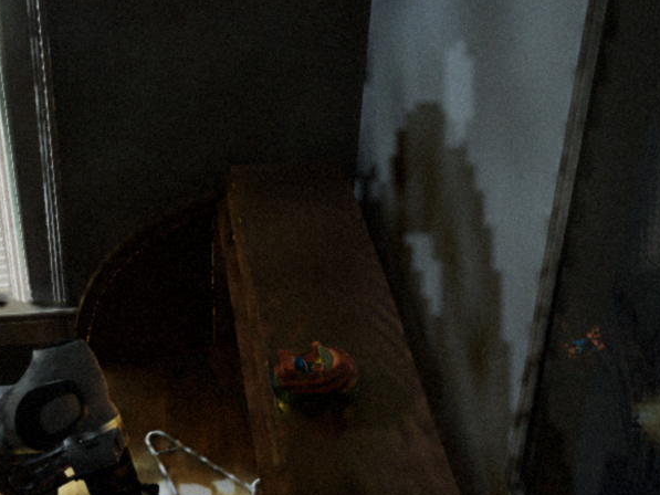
- How far are the orange toy car at (290, 370) and pixel (52, 346) from each other? Roughly is fine.
- 33 cm
- Along the viewing direction, how far away is the orange toy car at (290, 370)? Roughly is fine.
- 158 cm
- Checking: how far is pixel (198, 456) from my camera right now? Roughly is fine.
- 210 cm
- Range to pixel (559, 335)? Roughly is fine.
- 117 cm
- Pixel (296, 465) is how far from pixel (35, 362)? Roughly is fine.
- 39 cm
- Is it the case that pixel (52, 346) lies farther from the camera than pixel (658, 30)?
- Yes
- I need to know if pixel (35, 362) is closer than 90 cm to the camera.
- No
